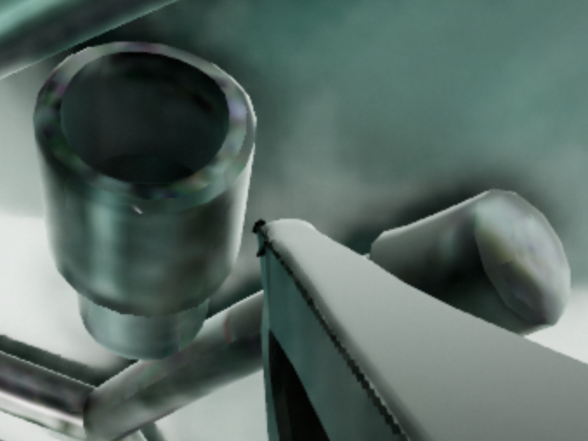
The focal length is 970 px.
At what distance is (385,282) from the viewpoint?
0.250 ft

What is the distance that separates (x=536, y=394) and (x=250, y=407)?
0.134 meters

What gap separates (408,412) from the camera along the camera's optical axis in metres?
0.049

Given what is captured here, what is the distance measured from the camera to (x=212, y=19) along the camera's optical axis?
0.353 feet

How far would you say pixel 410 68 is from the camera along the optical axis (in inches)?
4.28

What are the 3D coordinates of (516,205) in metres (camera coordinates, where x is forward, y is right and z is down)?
(0.118, 0.026, -0.002)

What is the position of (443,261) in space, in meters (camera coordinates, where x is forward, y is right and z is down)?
(0.115, 0.017, 0.005)

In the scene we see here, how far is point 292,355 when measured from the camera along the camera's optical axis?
82 mm

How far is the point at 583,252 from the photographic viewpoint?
0.129 meters

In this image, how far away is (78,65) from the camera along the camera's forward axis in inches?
4.21

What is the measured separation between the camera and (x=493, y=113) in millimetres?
112
